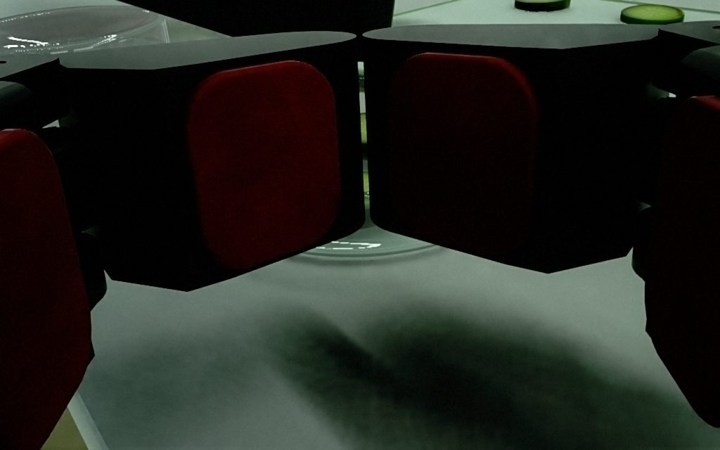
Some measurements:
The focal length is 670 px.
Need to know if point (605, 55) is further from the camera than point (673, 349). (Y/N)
Y
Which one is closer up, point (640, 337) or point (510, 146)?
point (510, 146)
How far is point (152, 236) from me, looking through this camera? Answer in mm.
114 millimetres
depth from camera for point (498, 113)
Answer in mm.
108 millimetres
